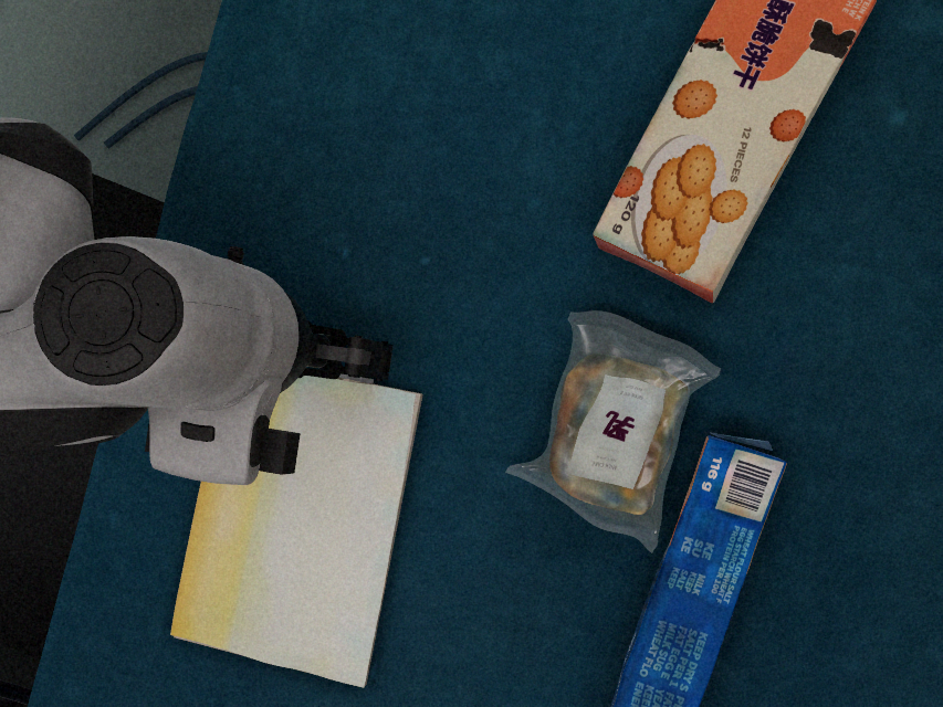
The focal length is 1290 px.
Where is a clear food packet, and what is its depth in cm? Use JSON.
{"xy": [619, 363], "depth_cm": 84.6}
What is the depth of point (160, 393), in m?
0.641
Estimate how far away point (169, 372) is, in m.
0.625
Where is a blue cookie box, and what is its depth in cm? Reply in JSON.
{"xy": [719, 506], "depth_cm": 82.3}
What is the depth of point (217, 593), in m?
0.940
